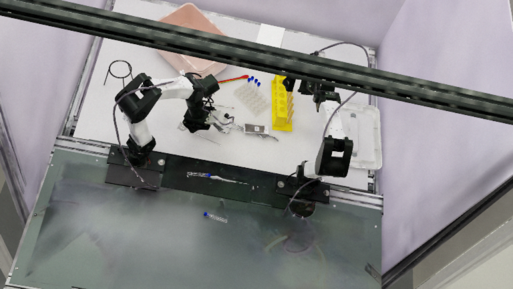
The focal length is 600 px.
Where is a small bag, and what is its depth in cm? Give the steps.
Position in the image: (252, 127)
Edges: (243, 127), (268, 130)
Apparent span = sqrt((268 - 243)^2 + (130 - 127)^2) = 25 px
True span ≈ 9.4 cm
Depth = focal length * true span / apparent span = 600 * 9.4 / 25 = 225.6 cm
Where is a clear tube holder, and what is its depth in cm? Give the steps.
Position in the image: (244, 94)
Edges: (239, 86), (265, 111)
Apparent span = sqrt((265 - 239)^2 + (111 - 86)^2) = 36 px
True span ≈ 14.1 cm
Depth = focal length * true span / apparent span = 600 * 14.1 / 36 = 235.0 cm
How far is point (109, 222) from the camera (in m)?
2.011
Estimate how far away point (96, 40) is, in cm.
242.5
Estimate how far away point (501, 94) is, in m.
1.539
